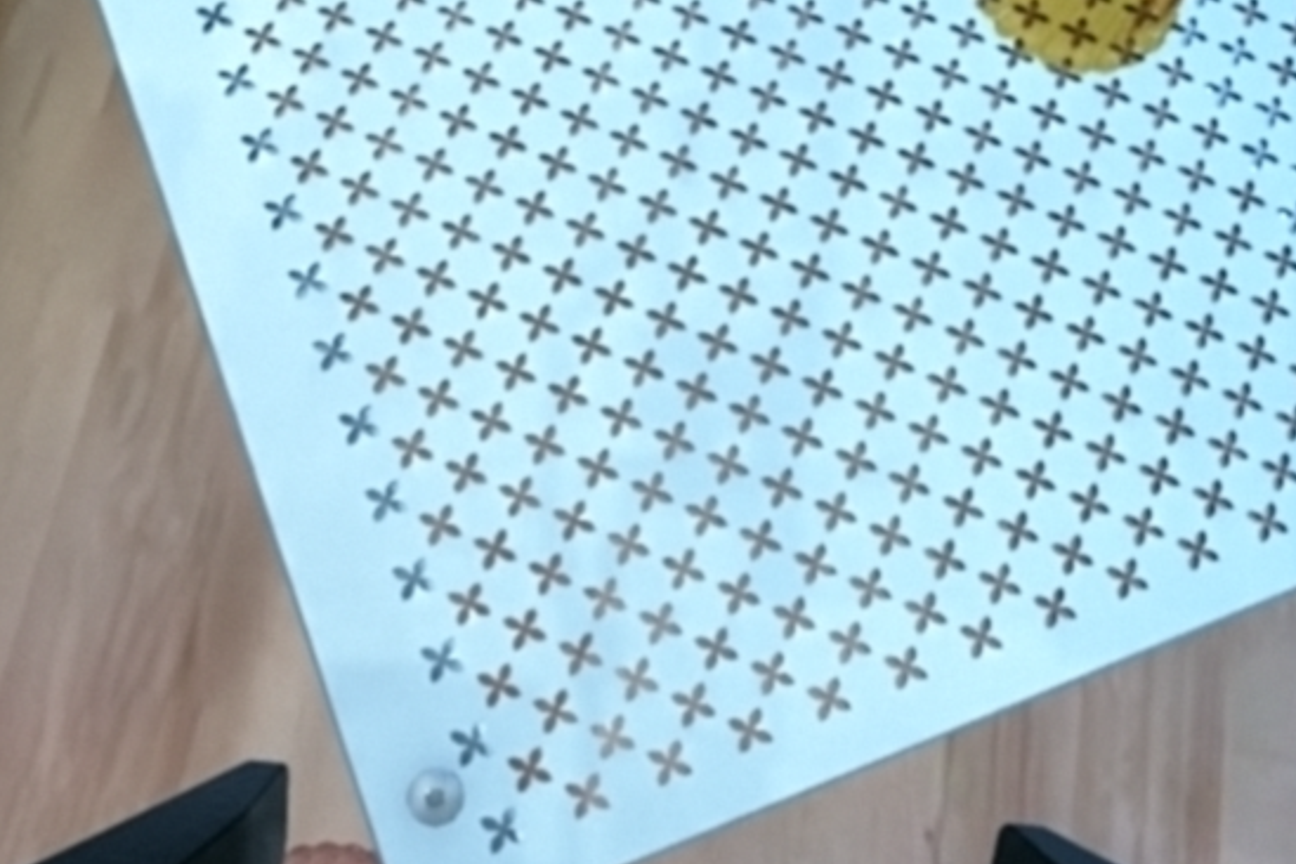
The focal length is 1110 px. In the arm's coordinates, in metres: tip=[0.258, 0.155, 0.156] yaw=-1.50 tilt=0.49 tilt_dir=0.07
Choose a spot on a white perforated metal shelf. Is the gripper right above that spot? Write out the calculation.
White perforated metal shelf: pixel (241, 161)
Where the gripper would land: (599, 823)
Error right in the image ~ -0.067 m
Error up in the image ~ 0.099 m
Image right, in the arm's axes = (cos(yaw), sin(yaw)) = (cos(-1.50), sin(-1.50)) = (0.071, -0.997)
Image up, in the arm's axes = (-sin(yaw), cos(yaw)) = (0.997, 0.071)
Move = error right * image right + error up * image up = -0.067 * (0.071, -0.997) + 0.099 * (0.997, 0.071) = (0.094, 0.074) m
Target = tip + move = (0.258, 0.155) + (0.094, 0.074) = (0.352, 0.229) m
Distance to move = sqrt(0.094**2 + 0.074**2) = 0.120 m
Lined up (within 0.02 m)? 0.120 >= 0.02, so no
